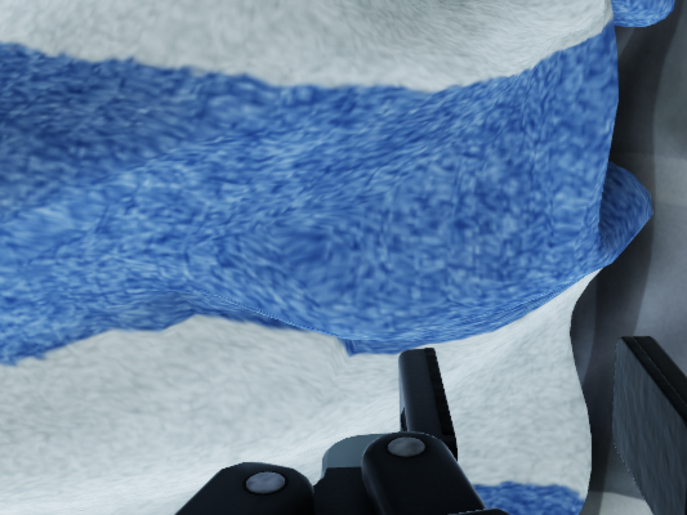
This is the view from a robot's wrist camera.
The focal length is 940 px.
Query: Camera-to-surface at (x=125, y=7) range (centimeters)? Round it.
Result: 16
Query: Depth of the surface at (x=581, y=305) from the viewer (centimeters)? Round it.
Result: 21
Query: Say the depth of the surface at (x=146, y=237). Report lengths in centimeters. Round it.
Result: 17
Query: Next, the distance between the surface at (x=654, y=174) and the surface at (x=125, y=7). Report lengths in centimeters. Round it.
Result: 11
